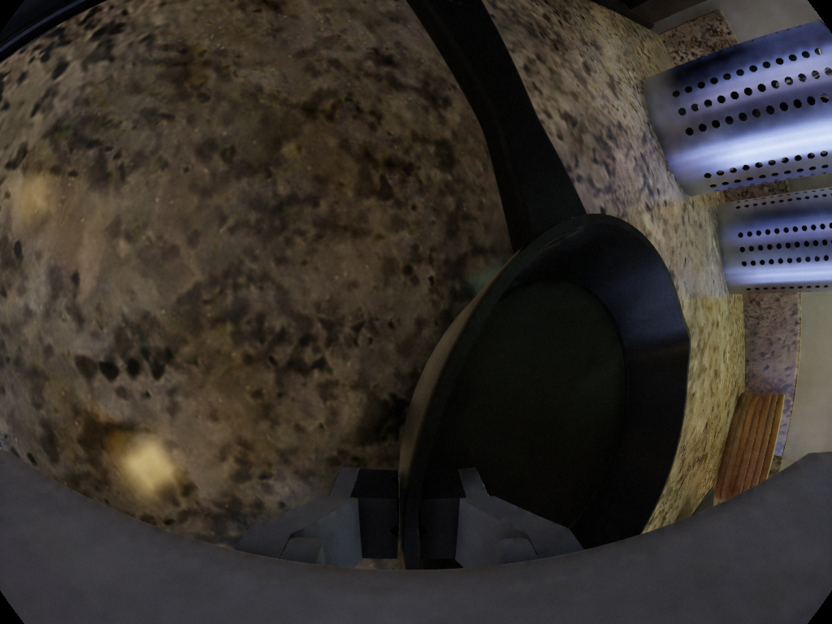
How far do I shift left or right to line up with the silver utensil holder near [690, 158], in centimetres? Tell me briefly. -> About 21.2 centimetres to the right.
How far do I shift left or right to line up with the utensil holder near [776, 214], in centimetres? Tell me briefly. -> About 38.4 centimetres to the right.
Please tell me the depth of the silver utensil holder near [690, 158] as seen from the camera. Give it in centimetres. Tell me briefly. -> That's 18.4 centimetres.
